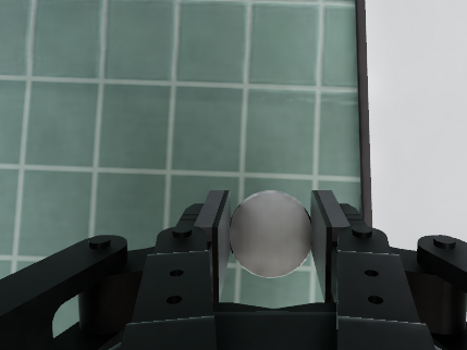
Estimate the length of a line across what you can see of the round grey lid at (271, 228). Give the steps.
Physical size: about 3.0 cm
Edge pixels: (271, 190), (271, 278)
Size in pixels = 278 - 190 = 88 px
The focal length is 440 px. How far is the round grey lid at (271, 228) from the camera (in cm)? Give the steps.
Distance from the camera = focal length * physical size / size in pixels = 440 * 3.0 / 88 = 15.0 cm
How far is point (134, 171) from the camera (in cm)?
23.2
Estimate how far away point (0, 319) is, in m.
0.075
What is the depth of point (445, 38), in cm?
23.3
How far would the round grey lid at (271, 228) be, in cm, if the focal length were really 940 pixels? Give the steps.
Distance from the camera = focal length * physical size / size in pixels = 940 * 3.0 / 88 = 32.0 cm
